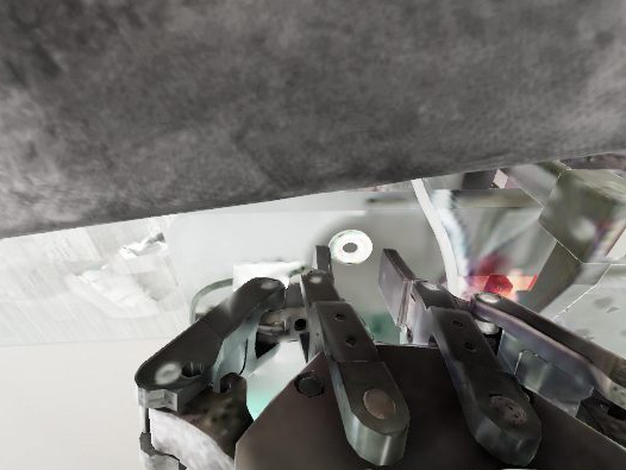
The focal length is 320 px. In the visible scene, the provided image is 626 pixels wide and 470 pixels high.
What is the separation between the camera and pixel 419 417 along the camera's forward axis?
7.7 cm

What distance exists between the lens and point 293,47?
0.078 meters

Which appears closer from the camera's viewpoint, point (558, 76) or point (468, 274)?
point (558, 76)

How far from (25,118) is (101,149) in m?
0.022

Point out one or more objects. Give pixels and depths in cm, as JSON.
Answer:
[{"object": "washer", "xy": [345, 235], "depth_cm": 16.5}]

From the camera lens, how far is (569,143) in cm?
9.7

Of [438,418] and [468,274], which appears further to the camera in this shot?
[468,274]

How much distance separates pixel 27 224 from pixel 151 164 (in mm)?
58

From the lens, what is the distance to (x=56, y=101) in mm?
82

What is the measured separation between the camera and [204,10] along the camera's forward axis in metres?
0.071

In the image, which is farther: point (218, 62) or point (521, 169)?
point (521, 169)

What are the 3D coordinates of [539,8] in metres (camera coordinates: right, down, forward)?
(0.053, -0.055, 0.076)

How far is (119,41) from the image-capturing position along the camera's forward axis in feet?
0.243

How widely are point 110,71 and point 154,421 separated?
9.0 centimetres

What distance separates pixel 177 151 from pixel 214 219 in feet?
0.228

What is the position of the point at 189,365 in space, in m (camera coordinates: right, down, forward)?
(-0.032, 0.032, 0.080)

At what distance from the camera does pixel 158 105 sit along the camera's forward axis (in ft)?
0.277

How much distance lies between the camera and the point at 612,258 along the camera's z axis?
0.404ft
